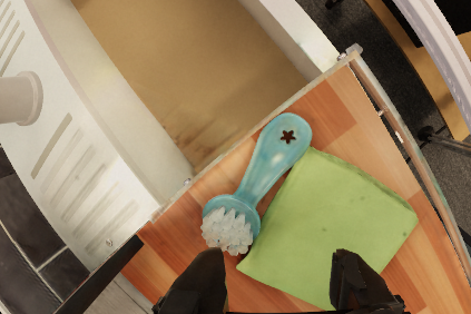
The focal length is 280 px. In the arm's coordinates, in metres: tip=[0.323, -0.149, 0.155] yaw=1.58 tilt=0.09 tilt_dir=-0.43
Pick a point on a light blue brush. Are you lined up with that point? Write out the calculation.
Light blue brush: pixel (219, 216)
Going straight down, the gripper lands at: (280, 225)
Offset right in the picture ≈ -0.036 m
Offset up in the picture ≈ 0.016 m
Picture right, in the arm's axes = (cos(yaw), sin(yaw)) = (cos(1.58), sin(1.58)) = (-0.009, 1.000)
Picture up, in the arm's axes = (-sin(yaw), cos(yaw)) = (-1.000, -0.009)
Move = offset right × picture right + offset up × picture up = -0.036 × (-0.009, 1.000) + 0.016 × (-1.000, -0.009) = (-0.016, -0.036) m
Target = tip + move = (0.323, -0.149) + (-0.016, -0.036) = (0.307, -0.185) m
Length of the move = √((-0.016)² + (-0.036)²) = 0.039 m
Lined up (within 0.02 m)? 0.039 ≥ 0.02, so no
